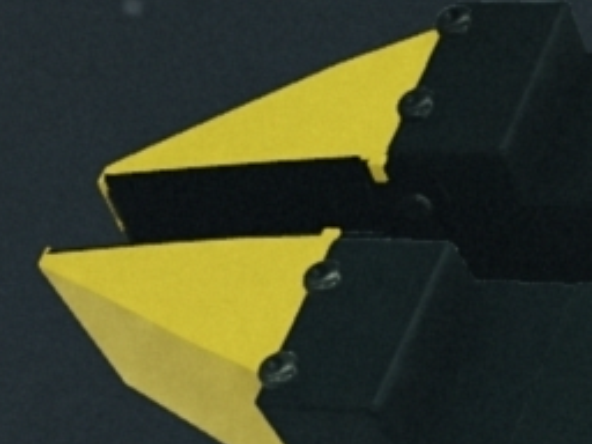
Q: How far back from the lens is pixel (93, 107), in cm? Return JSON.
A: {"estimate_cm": 62.5}
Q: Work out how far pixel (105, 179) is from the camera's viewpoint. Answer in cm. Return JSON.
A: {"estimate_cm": 36.8}
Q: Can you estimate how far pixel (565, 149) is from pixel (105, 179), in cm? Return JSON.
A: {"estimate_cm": 4.9}
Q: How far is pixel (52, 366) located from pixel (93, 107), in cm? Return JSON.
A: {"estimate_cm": 5.2}
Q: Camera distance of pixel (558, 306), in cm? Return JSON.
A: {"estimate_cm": 33.2}
